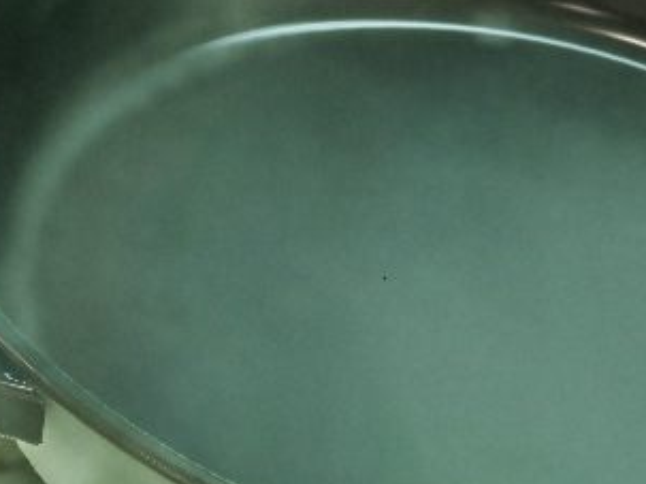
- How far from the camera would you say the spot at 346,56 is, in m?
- 0.568 m.
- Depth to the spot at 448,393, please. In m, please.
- 0.519 m.
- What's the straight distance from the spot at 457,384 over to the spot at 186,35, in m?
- 0.070 m.
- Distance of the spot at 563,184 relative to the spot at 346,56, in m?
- 0.035 m.
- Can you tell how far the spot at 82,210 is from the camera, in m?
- 0.536 m.
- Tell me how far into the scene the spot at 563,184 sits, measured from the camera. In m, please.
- 0.554 m.
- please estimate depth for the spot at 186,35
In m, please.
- 0.564 m.
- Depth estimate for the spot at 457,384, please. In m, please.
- 0.521 m.
